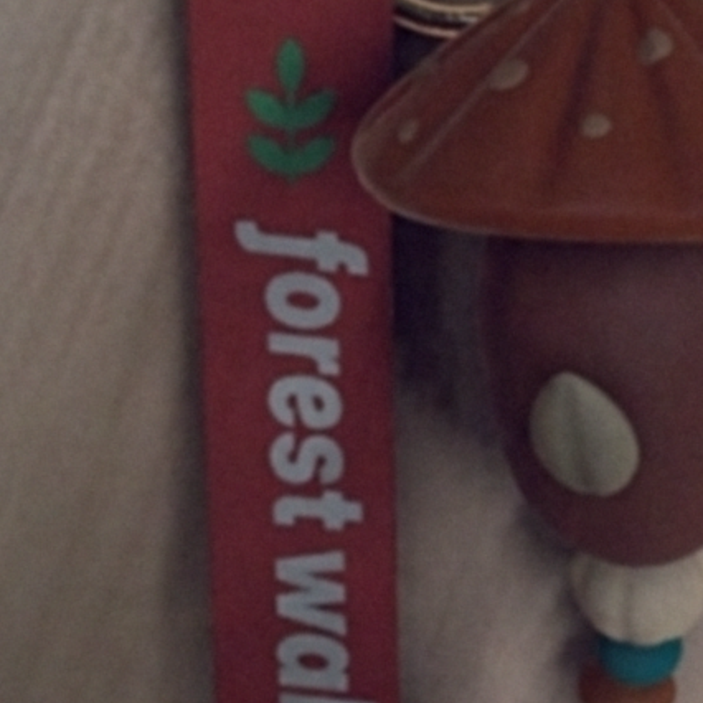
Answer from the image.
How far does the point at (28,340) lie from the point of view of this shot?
around 11.6 centimetres

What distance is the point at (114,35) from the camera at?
around 11.0 centimetres

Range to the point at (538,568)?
around 12.2 centimetres

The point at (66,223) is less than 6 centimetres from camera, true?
no

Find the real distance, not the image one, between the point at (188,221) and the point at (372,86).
around 2.0 centimetres

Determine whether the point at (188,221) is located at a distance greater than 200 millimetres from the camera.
no

